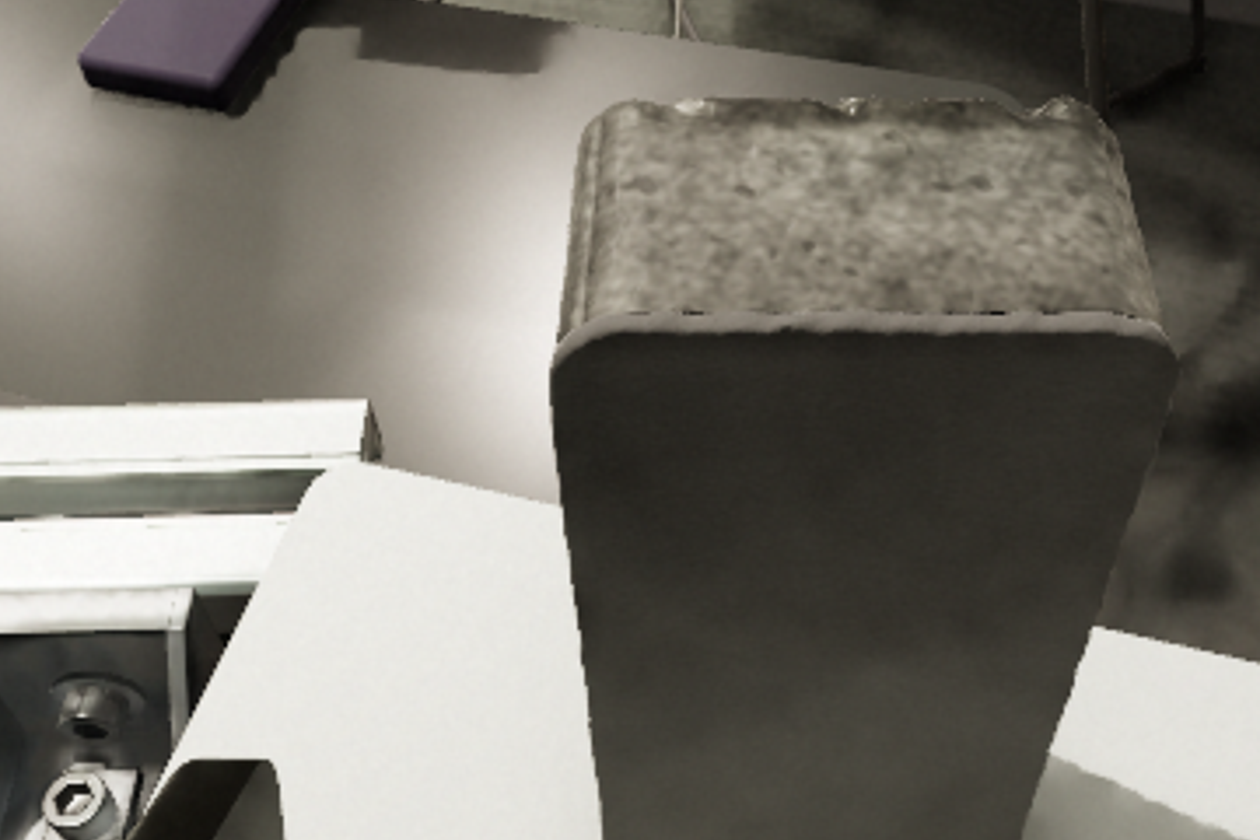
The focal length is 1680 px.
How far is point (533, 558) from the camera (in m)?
0.266
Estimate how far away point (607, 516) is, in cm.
15.2
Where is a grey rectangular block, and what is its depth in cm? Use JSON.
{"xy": [841, 614], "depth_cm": 16.7}
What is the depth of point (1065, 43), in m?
1.524
